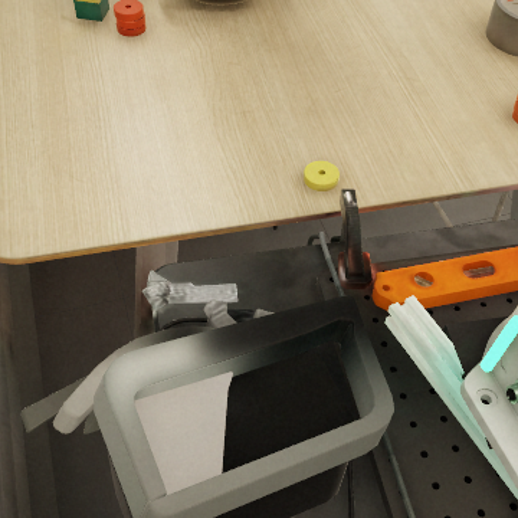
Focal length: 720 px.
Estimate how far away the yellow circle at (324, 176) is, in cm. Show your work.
Real size ≈ 3.6 cm
Endpoints: (303, 176), (339, 176)
Apparent size = 339 - 303 = 36 px
Distance = focal length · real size / apparent size = 720 · 3.6 / 36 = 72.0 cm
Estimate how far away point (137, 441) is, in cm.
45.8
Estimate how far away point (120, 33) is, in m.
0.893
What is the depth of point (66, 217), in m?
0.689
